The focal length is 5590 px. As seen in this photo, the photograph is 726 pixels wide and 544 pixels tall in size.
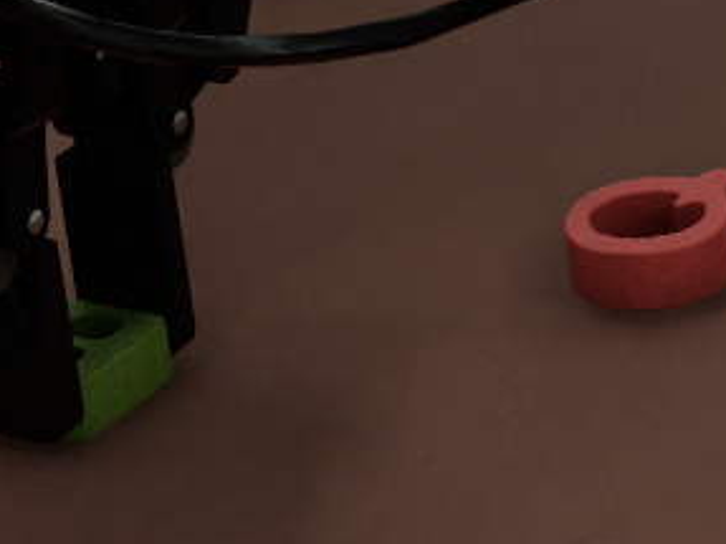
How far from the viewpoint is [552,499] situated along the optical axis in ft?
3.195

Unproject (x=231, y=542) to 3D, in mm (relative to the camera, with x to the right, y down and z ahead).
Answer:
(-23, 47, 974)

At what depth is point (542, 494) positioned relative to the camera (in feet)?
3.202

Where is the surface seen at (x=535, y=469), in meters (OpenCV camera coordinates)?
(0.030, 0.035, 0.985)

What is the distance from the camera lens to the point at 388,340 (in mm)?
1038

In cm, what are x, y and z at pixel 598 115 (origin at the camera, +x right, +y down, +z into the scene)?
(4.7, -3.1, 111.7)

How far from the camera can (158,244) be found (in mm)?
1022

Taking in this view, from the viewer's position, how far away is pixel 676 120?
43.72 inches

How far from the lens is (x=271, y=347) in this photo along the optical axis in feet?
3.416

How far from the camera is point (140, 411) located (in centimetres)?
102.5

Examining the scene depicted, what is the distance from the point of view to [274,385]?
1.027 m

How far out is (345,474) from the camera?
0.992 meters
